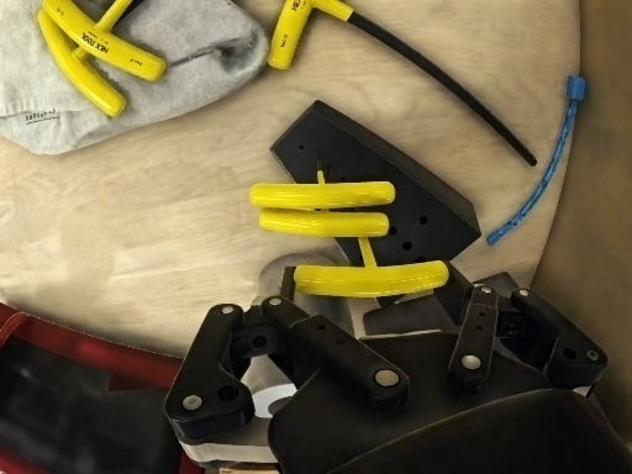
If I wanted my jaws lined up with the yellow handled wrench near (x=98, y=45), how far would I slide sideways?
Options: right 18.6 cm | left 18.6 cm
left 18.6 cm

Please report the up or down distance, in the wrist camera image, between the gripper's pointing line and the yellow handled wrench near (x=98, y=45).
Options: down 16.0 cm | up 16.0 cm
up 16.0 cm

How far across, left or right, is the large yellow-handled wrench near (x=293, y=16) from the jaws?
Options: right 4.3 cm | left 4.3 cm
left 4.3 cm

depth of the large yellow-handled wrench near (x=293, y=16)
Options: 17.6 cm | 8.1 cm | 38.5 cm | 3.7 cm
17.6 cm

How much approach distance remains between the fingertips and the yellow handled wrench near (x=98, y=45)?
Options: 2.1 cm | 3.2 cm
3.2 cm

